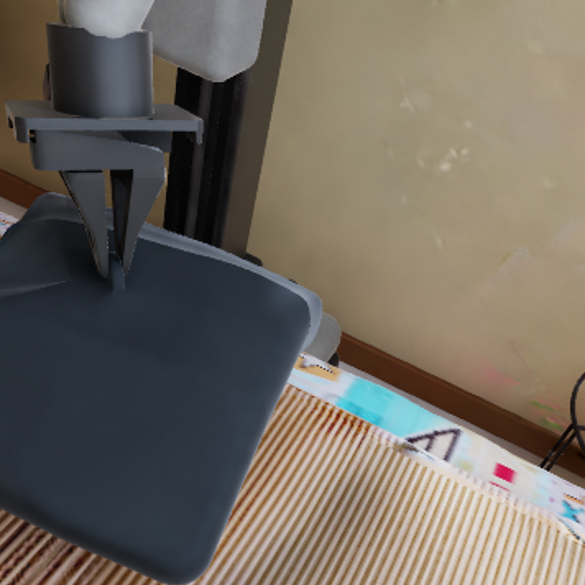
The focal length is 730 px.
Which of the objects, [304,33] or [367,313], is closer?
[304,33]

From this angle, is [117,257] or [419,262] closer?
[117,257]

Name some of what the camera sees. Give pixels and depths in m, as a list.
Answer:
- dark slate-blue folded garment [2,409]: 0.425 m

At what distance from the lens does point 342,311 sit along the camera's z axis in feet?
4.705

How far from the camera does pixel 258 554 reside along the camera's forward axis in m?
0.511

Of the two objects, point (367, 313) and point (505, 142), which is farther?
point (367, 313)

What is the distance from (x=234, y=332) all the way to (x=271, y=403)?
0.052 m

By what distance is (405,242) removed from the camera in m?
1.292

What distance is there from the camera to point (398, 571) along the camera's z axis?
51.6cm

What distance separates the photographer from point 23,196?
5.425 ft

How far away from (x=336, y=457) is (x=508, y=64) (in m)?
0.724

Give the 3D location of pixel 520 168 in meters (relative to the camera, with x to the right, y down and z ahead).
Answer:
(0.356, -0.193, 1.132)

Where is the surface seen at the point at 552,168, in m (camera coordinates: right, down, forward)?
(0.400, -0.190, 1.109)

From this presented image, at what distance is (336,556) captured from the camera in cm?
51.9

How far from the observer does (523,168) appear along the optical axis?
1130 millimetres

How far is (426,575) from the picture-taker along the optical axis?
0.516 meters

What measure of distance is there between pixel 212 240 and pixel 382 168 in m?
0.330

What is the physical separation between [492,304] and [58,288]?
3.087 ft
